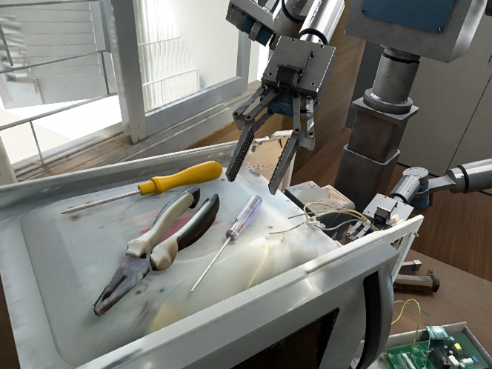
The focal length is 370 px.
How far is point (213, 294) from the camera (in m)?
0.392
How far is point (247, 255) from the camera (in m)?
0.432
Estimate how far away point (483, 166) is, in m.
0.853
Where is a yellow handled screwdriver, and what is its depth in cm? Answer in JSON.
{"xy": [146, 188], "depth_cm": 48.1}
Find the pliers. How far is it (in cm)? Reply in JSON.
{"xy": [115, 289], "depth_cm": 36.1}
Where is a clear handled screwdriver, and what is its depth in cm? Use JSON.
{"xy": [244, 214], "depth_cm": 46.5}
